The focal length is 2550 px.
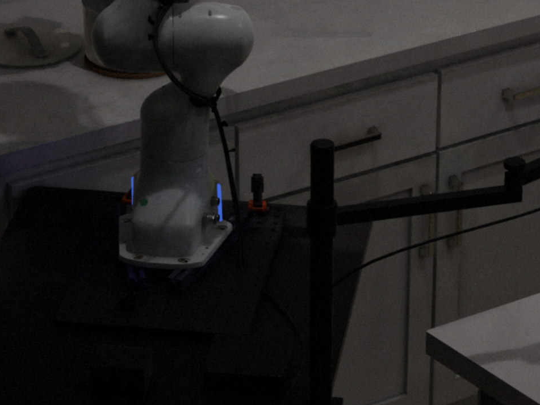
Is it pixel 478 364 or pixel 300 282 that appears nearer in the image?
pixel 478 364

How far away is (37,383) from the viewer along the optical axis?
378.9 cm

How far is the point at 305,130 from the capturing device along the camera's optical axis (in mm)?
4707

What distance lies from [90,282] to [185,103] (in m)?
0.32

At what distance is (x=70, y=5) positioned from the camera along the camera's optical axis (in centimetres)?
496.7

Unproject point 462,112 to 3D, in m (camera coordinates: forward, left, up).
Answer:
(4.920, -0.372, 0.174)

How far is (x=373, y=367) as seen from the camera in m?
5.04

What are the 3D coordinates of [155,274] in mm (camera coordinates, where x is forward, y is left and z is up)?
(4085, 183, -115)

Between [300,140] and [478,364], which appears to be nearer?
[478,364]

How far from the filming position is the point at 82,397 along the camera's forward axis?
147.70 inches

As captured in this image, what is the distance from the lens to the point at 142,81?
4.62 metres

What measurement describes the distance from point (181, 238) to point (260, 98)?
617mm

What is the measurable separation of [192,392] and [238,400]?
72 mm

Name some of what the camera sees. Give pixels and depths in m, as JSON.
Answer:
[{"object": "white pot lid", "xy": [54, 49], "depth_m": 4.742}, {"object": "small black box", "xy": [244, 360], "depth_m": 3.790}]

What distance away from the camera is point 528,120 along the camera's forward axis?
5031 mm

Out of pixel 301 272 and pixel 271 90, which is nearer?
pixel 301 272

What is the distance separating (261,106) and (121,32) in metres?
0.71

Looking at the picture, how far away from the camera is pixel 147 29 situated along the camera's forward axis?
3981mm
